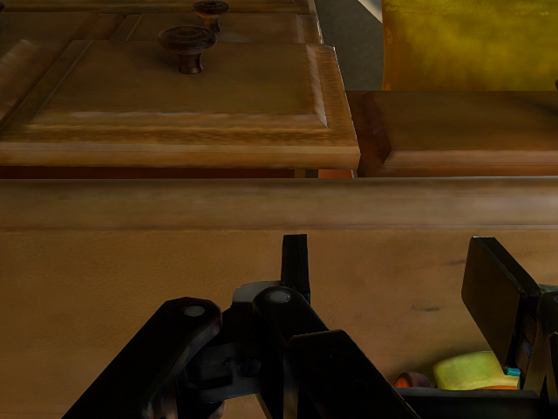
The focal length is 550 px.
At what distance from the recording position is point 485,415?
90 mm

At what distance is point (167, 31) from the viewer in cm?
31.3

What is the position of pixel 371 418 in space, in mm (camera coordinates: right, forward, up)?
(14, 79, -31)

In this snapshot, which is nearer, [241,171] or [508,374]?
[508,374]

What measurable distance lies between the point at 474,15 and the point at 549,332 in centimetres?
38.6

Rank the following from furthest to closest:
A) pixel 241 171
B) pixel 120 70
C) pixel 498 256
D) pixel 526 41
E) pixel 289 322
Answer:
pixel 526 41, pixel 241 171, pixel 120 70, pixel 498 256, pixel 289 322

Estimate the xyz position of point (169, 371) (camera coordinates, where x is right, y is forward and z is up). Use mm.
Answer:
(-20, 97, -29)

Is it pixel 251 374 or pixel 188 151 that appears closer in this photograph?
pixel 251 374

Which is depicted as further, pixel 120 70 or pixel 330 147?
pixel 120 70

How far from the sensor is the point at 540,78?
18.19 inches

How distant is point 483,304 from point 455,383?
0.460 ft

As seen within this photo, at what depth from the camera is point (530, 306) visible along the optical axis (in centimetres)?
13.0

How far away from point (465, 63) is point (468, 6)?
43mm

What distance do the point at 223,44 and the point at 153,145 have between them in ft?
0.394

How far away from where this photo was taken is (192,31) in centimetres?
30.6

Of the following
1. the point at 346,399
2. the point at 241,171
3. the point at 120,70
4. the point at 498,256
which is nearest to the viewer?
the point at 346,399

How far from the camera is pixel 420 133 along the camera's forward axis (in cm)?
30.1

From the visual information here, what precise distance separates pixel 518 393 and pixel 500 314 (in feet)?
0.152

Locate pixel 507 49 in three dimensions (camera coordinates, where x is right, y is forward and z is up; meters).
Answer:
(0.180, 0.450, 0.125)

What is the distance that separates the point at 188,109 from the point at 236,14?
252 mm

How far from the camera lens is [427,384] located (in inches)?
11.16

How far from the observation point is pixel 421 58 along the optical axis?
46.7cm

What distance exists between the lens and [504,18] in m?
0.441
